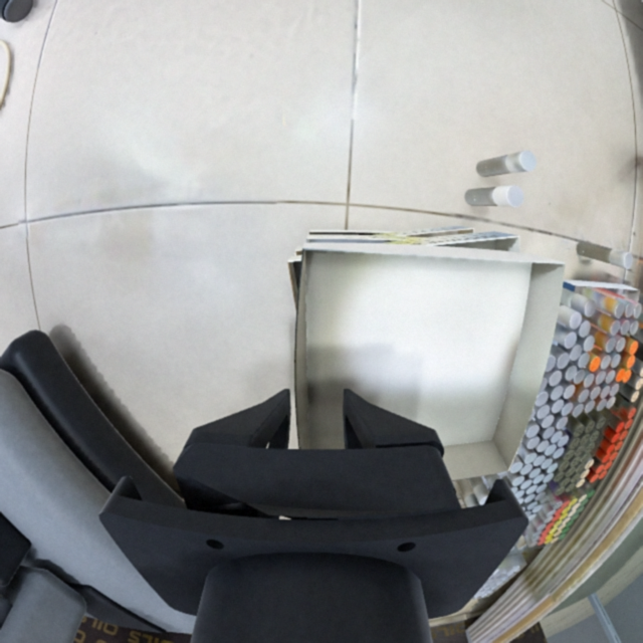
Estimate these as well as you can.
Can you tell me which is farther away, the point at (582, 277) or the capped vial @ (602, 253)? the point at (582, 277)
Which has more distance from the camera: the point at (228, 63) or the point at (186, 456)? the point at (228, 63)
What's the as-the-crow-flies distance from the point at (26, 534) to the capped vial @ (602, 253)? 76.4 centimetres
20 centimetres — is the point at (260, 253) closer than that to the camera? no
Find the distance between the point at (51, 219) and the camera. 28.5 centimetres
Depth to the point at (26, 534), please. 22.3 centimetres
